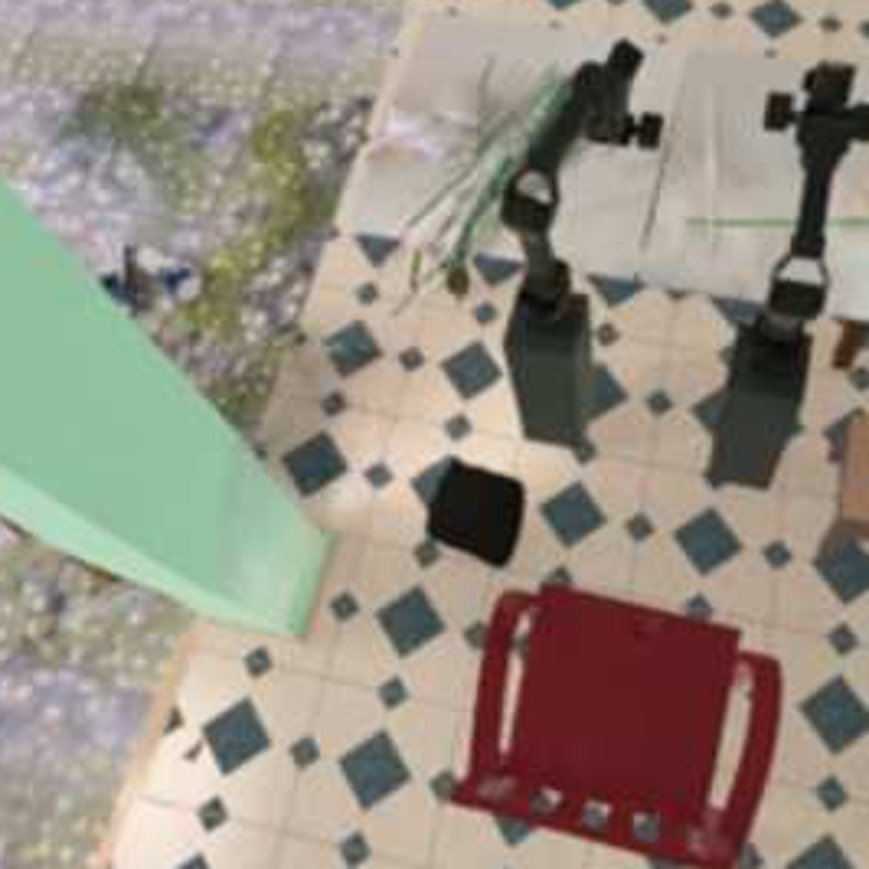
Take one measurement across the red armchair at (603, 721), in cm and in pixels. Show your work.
Actual size ≈ 49.3 cm
Endpoints: (477, 690), (770, 763)
Size in pixels = √((770 - 477)² + (763 - 690)²) = 302 px
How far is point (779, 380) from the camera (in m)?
1.848
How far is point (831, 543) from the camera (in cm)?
214.7
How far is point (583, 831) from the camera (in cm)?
143.0
